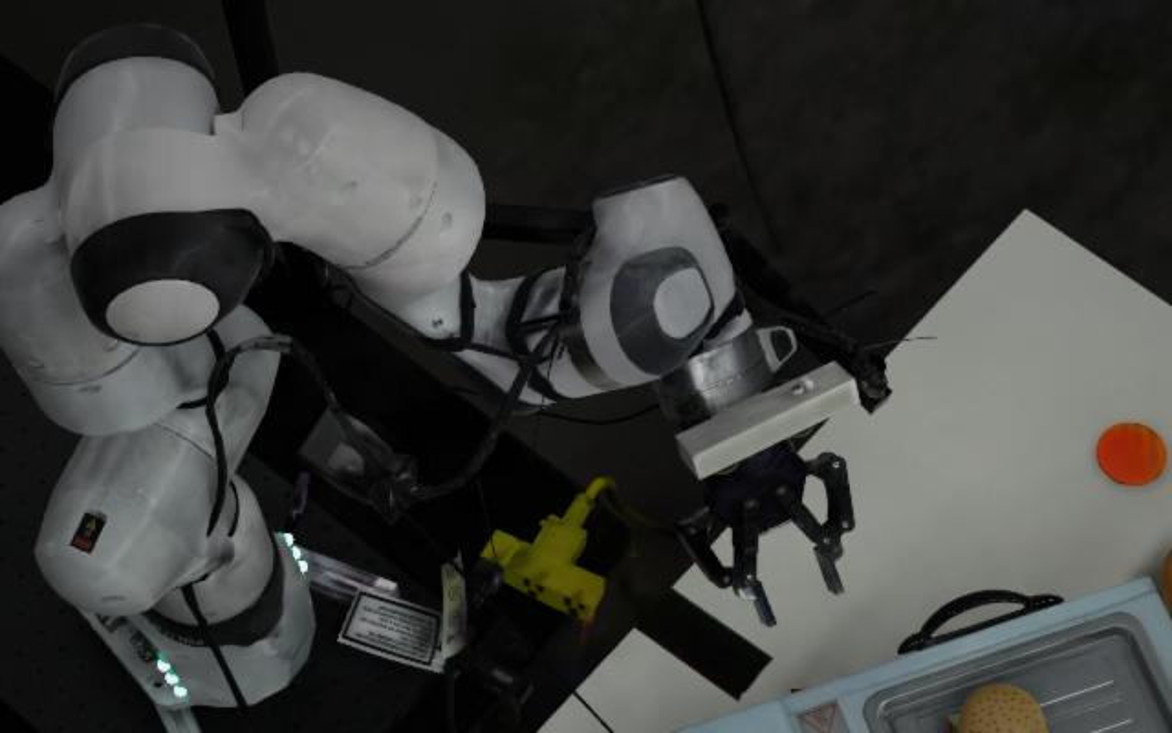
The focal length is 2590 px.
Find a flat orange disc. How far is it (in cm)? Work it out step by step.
Pixel: (1123, 446)
Edge pixels: (1097, 454), (1166, 454)
Size in the image = 1166 - 1097 = 69 px
Actual size ≈ 6.1 cm
Distance = focal length × actual size / size in the image = 2590 × 6.1 / 69 = 229.0 cm
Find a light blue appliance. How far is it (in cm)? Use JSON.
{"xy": [786, 711], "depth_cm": 198.1}
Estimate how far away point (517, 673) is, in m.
2.159
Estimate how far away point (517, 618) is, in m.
2.236
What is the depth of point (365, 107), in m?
1.622
